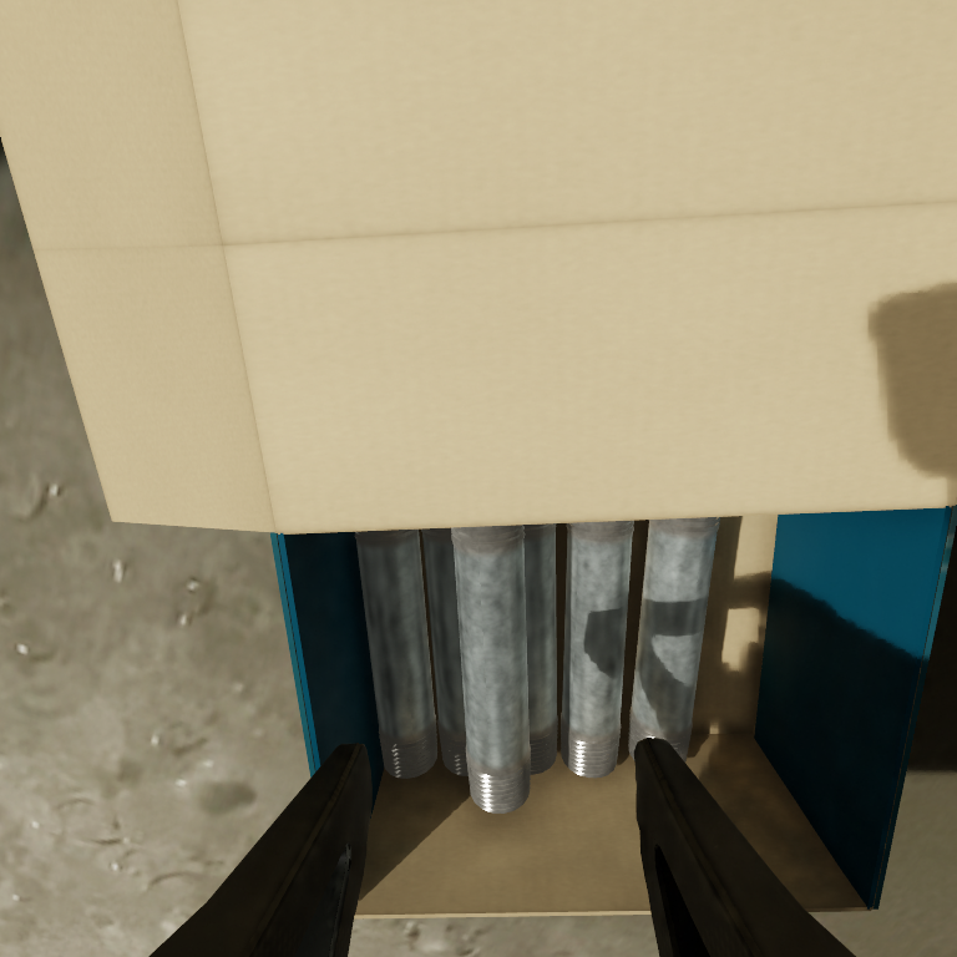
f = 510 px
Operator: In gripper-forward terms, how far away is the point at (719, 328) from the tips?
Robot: About 3.1cm along the axis.
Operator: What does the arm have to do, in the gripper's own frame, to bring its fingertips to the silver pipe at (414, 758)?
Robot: Move 2.7cm to the left, 6.7cm down and 5.1cm forward.
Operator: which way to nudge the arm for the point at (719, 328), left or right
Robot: Right, as far as I can tell.
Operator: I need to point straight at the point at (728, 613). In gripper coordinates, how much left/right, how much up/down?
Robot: The alignment correction needed for the point at (728, 613) in the tool frame is 7.8cm to the right and 2.7cm down.
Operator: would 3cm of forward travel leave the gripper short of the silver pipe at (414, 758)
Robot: yes
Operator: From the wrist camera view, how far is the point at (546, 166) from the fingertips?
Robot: Estimated at 10.4cm.
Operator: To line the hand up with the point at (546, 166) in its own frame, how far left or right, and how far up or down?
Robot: The sideways and vertical offset from the gripper's axis to the point at (546, 166) is 0.6cm to the right and 9.8cm up.
